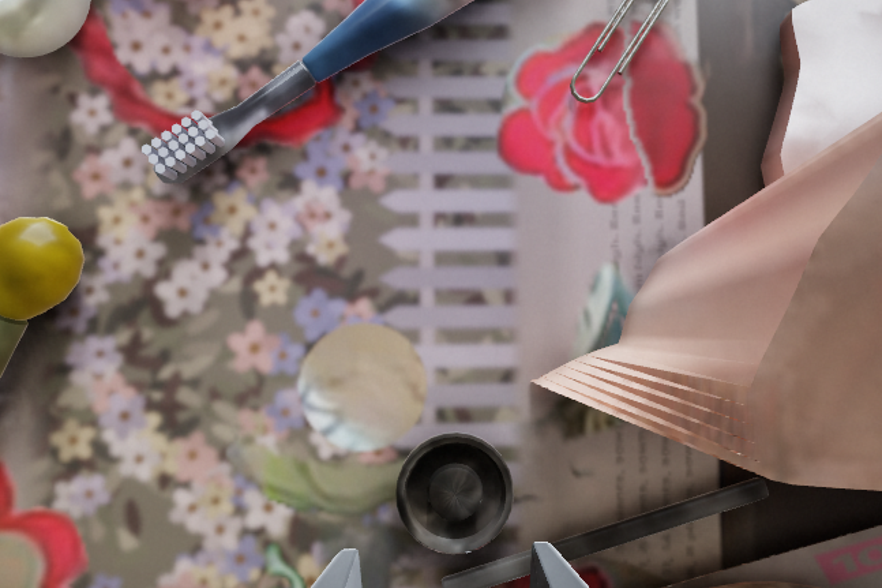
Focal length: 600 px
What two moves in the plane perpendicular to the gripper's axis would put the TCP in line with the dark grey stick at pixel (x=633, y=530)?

right 1.7 inches and down 0.6 inches

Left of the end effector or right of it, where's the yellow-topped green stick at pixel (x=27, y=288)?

left

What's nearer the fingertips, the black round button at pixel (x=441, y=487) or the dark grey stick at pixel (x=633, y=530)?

the black round button

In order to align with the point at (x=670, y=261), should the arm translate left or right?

right

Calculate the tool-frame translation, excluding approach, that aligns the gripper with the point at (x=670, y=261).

right 1.9 inches and up 1.8 inches

